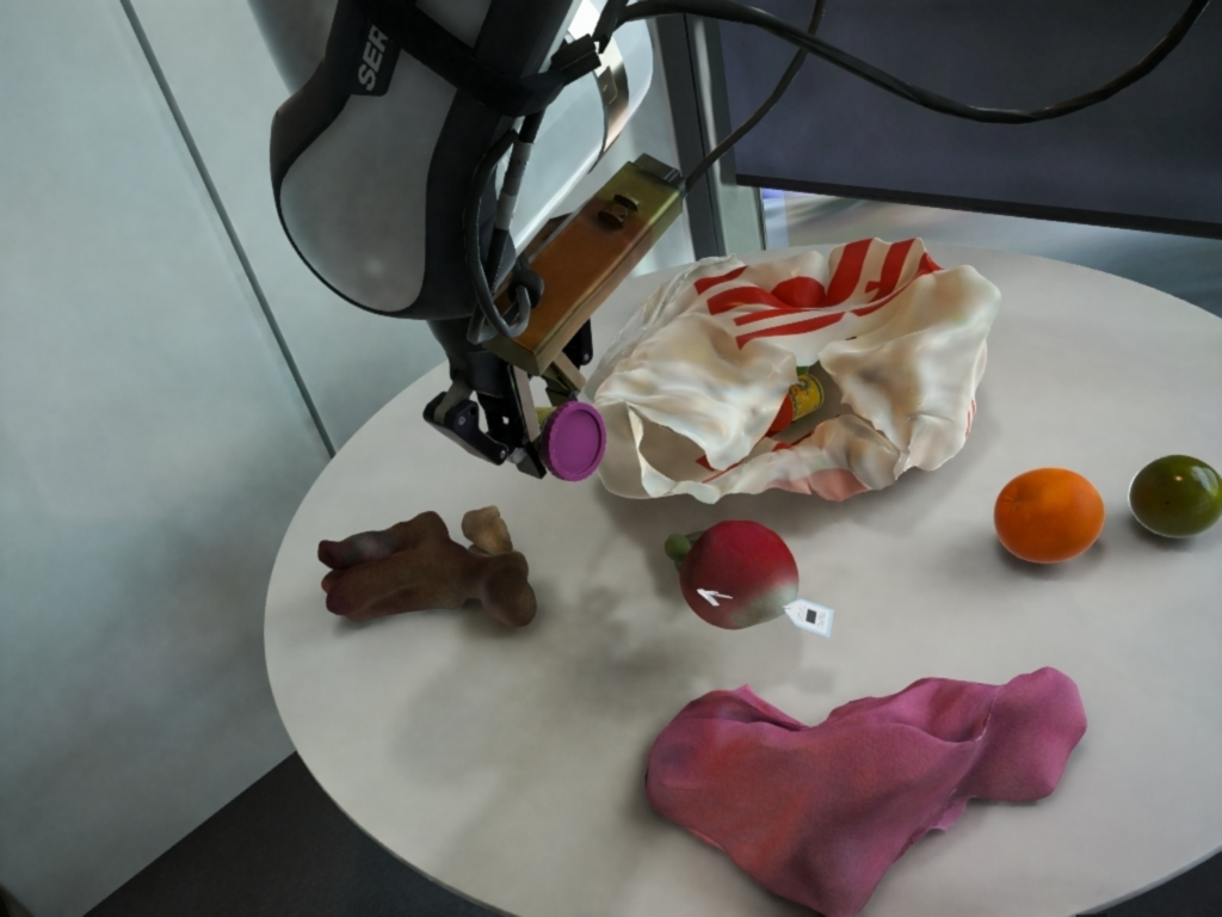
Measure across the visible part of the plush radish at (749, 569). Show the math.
Real size ≈ 7.6 cm
Opposite edges: (745, 627), (753, 521)
Size in pixels = sqrt((753 - 745)^2 + (627 - 521)^2) = 106 px
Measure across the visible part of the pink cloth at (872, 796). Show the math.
Real size ≈ 24.4 cm
Opposite edges: (654, 809), (1057, 785)
Size in pixels = sqrt((1057 - 654)^2 + (809 - 785)^2) = 404 px
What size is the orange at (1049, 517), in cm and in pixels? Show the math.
Real size ≈ 7.1 cm
Opposite edges: (1043, 468), (1055, 562)
Size in pixels = sqrt((1055 - 1043)^2 + (562 - 468)^2) = 95 px
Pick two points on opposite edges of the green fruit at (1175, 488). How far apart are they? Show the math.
Real size ≈ 6.1 cm
Opposite edges: (1175, 455), (1175, 537)
Size in pixels = 537 - 455 = 82 px
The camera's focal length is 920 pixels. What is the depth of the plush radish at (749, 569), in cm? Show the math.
Distance = focal length * real size / size in pixels = 920 * 7.6 / 106 = 66.0 cm
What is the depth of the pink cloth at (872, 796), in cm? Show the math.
Distance = focal length * real size / size in pixels = 920 * 24.4 / 404 = 55.6 cm
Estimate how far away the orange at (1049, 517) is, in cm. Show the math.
Distance = focal length * real size / size in pixels = 920 * 7.1 / 95 = 68.8 cm
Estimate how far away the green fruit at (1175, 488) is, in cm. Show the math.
Distance = focal length * real size / size in pixels = 920 * 6.1 / 82 = 68.4 cm
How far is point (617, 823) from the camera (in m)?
0.60
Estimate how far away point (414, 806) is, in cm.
64.2
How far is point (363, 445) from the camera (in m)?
1.08
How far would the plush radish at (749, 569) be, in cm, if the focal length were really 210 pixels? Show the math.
Distance = focal length * real size / size in pixels = 210 * 7.6 / 106 = 15.1 cm
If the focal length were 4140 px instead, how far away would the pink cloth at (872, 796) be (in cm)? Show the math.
Distance = focal length * real size / size in pixels = 4140 * 24.4 / 404 = 250.0 cm
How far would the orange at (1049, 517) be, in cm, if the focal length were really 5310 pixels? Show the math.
Distance = focal length * real size / size in pixels = 5310 * 7.1 / 95 = 396.9 cm
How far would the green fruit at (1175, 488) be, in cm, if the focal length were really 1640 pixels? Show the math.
Distance = focal length * real size / size in pixels = 1640 * 6.1 / 82 = 122.0 cm
